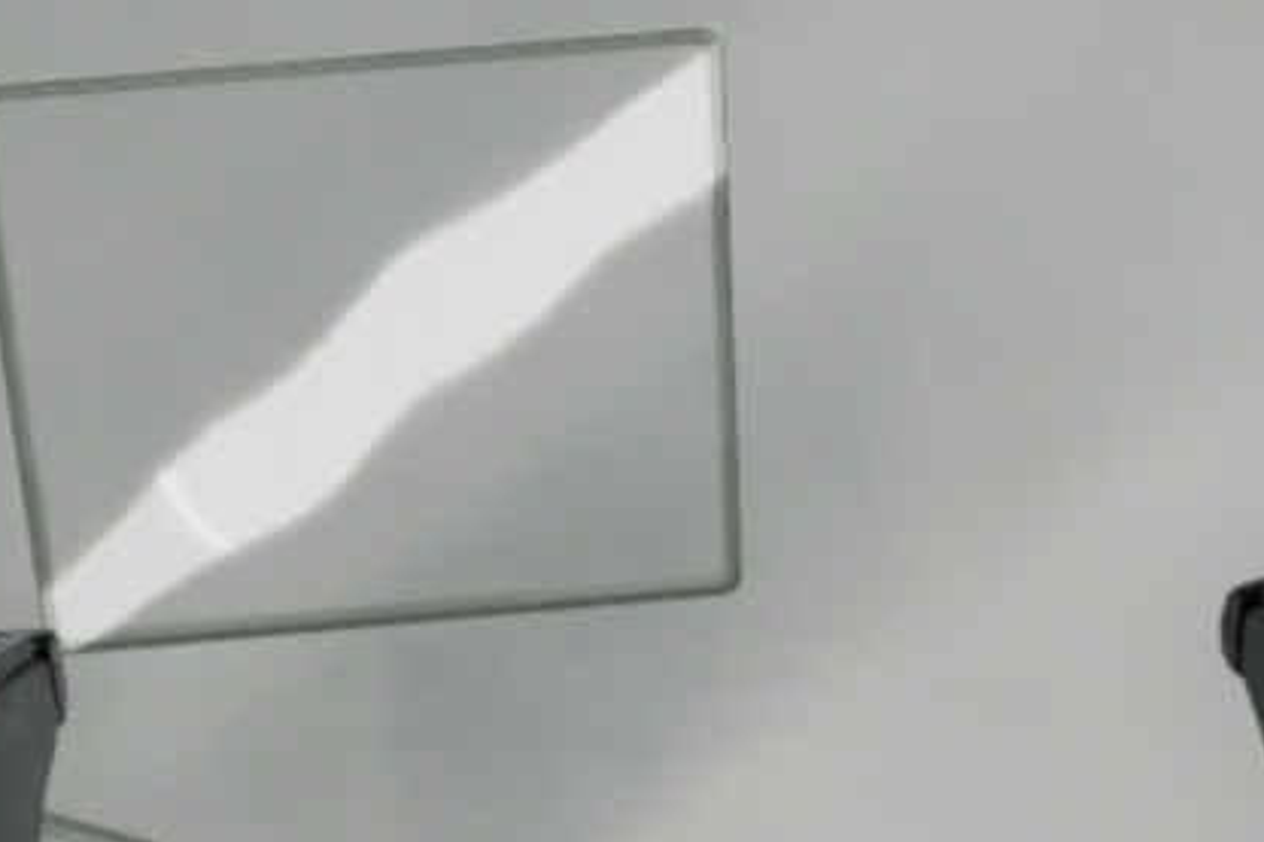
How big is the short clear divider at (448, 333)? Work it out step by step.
Actual size ≈ 5.1 cm
Opposite edges: (3, 370), (731, 311)
Size in the image = sqrt((731 - 3)^2 + (370 - 311)^2) = 730 px
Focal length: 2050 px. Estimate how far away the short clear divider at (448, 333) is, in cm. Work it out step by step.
Depth = focal length * actual size / size in the image = 2050 * 5.1 / 730 = 14.3 cm
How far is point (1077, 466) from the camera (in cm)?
15.0
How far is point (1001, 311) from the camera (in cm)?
14.6
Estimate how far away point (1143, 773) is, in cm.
15.9
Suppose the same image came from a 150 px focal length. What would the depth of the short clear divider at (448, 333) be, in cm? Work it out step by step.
Depth = focal length * actual size / size in the image = 150 * 5.1 / 730 = 1.0 cm
